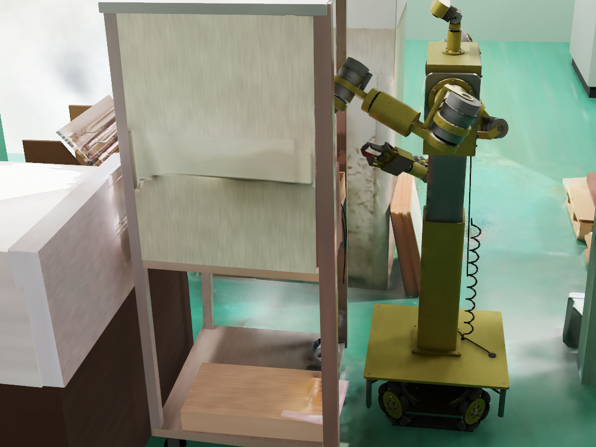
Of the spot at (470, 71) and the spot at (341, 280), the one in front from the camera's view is the spot at (470, 71).
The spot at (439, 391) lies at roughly 3.10 m from the camera.
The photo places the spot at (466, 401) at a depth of 3.02 m.
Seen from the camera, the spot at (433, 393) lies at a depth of 3.09 m.
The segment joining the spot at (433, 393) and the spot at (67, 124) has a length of 1.61 m.
